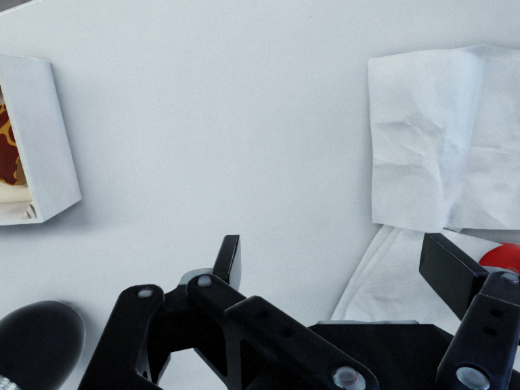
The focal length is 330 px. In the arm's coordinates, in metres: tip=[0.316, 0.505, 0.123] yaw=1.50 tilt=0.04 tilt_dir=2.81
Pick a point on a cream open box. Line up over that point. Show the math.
Cream open box: at (23, 75)
Going straight down, the gripper lands at: (294, 169)
Offset right in the image ~ -0.220 m
Offset up in the image ~ 0.089 m
Image right, in the arm's axes = (cos(yaw), sin(yaw)) = (cos(1.50), sin(1.50)) = (0.071, 0.997)
Image up, in the arm's axes = (-sin(yaw), cos(yaw)) = (-0.997, 0.071)
Move = offset right * image right + offset up * image up = -0.220 * (0.071, 0.997) + 0.089 * (-0.997, 0.071) = (-0.104, -0.213) m
New position = tip + move = (0.316, 0.505) + (-0.104, -0.213) = (0.212, 0.292) m
Distance to move = sqrt((-0.104)**2 + (-0.213)**2) = 0.237 m
Lined up already (within 0.02 m)? 0.237 >= 0.02, so no
